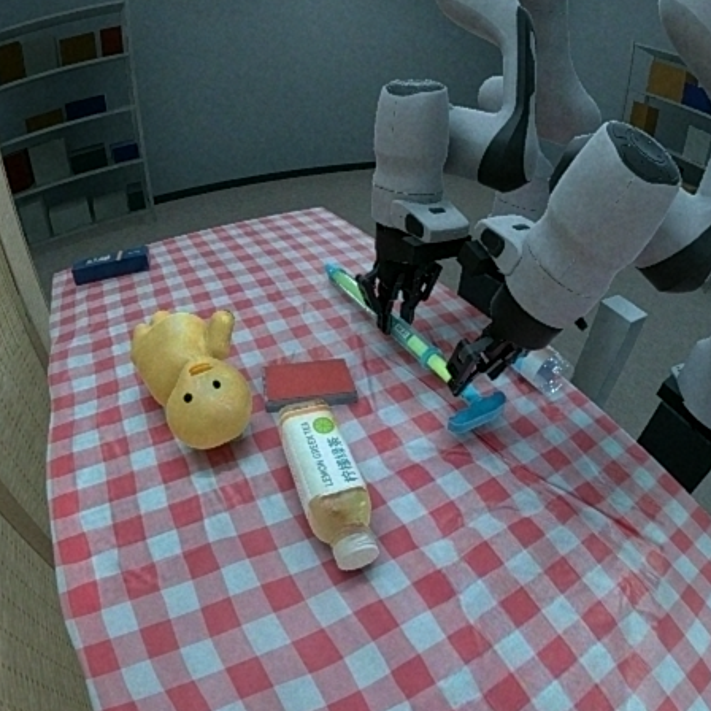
would the tea bottle at 318,465 be more than 0.12 meters across
True or false?
Answer: false
How far off is the yellow duck toy at 192,349 from whoever took this picture (metres)? Reply in plain English.
Answer: The depth is 0.502 meters.
